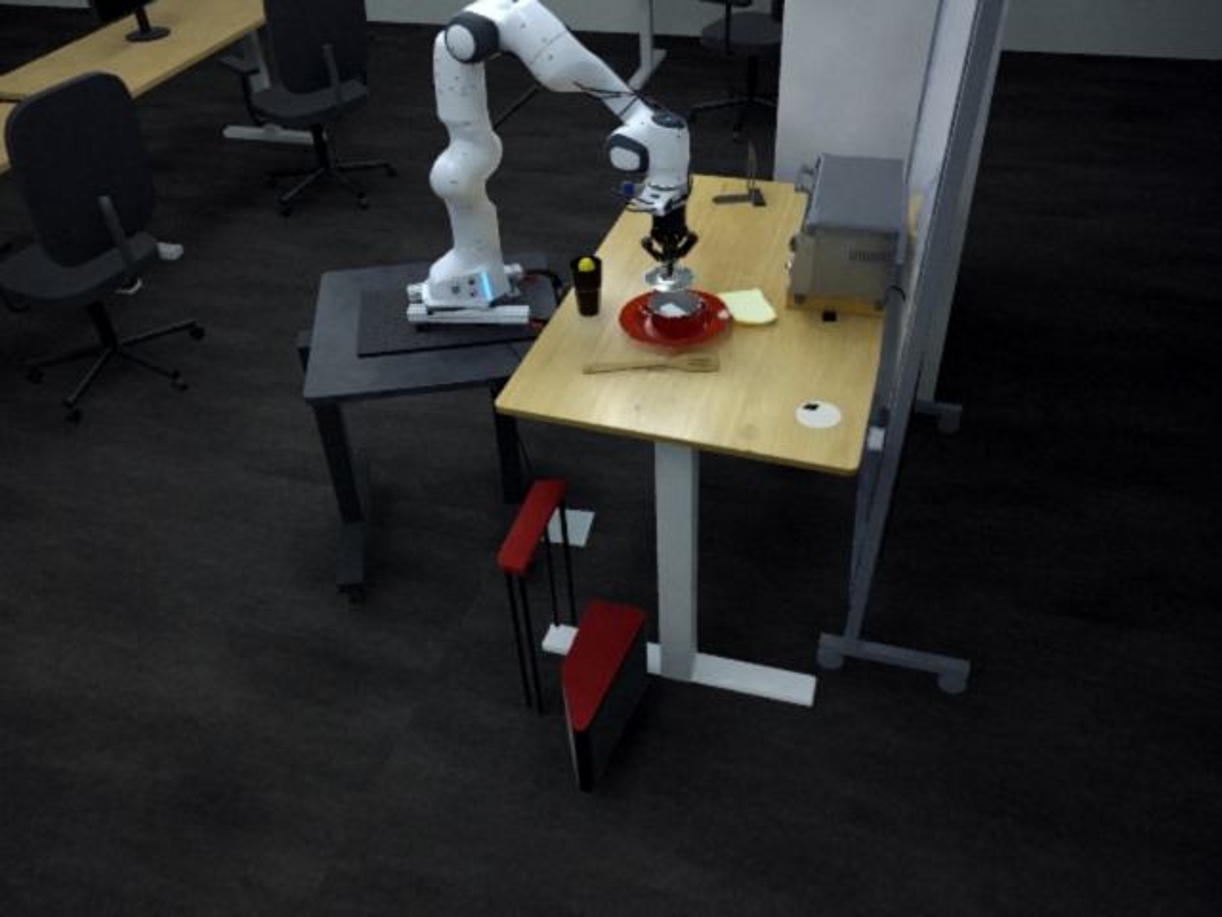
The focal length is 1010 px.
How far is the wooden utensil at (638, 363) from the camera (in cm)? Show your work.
Actual size ≈ 28.4 cm
Opposite edges: (590, 364), (719, 362)
Apparent size = √((719 - 590)² + (364 - 362)²) = 129 px
Depth = focal length × actual size / apparent size = 1010 × 28.4 / 129 = 222.4 cm
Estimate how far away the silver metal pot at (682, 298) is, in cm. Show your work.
Actual size ≈ 12.1 cm
Opposite edges: (649, 312), (702, 312)
Apparent size = 702 - 649 = 53 px
Depth = focal length × actual size / apparent size = 1010 × 12.1 / 53 = 230.6 cm
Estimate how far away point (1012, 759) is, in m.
2.367
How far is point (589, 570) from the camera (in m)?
2.905
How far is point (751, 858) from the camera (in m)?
2.209
